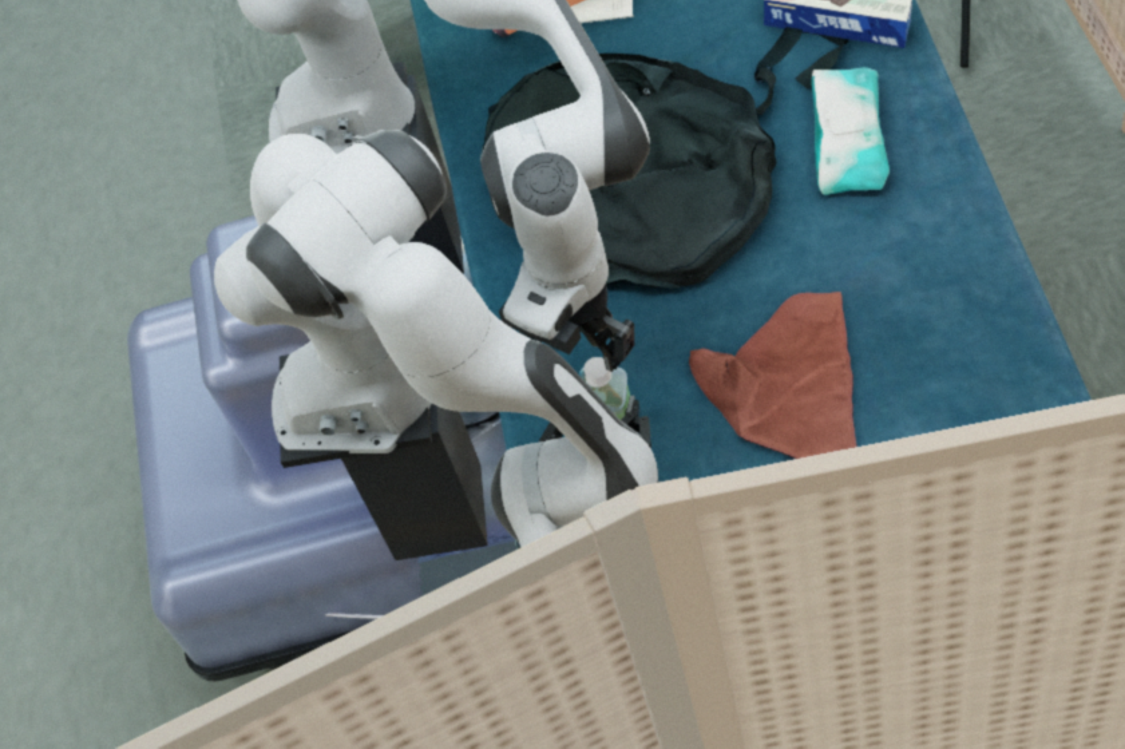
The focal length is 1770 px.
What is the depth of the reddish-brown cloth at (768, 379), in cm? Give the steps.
Physical size ≈ 18.7 cm
Edge pixels: (702, 389), (850, 368)
Size in the image = sqrt((850 - 702)^2 + (389 - 368)^2) = 149 px
Depth = focal length * physical size / size in the image = 1770 * 18.7 / 149 = 222.1 cm
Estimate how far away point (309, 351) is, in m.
2.320
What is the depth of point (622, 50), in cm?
262.7
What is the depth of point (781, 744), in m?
1.465
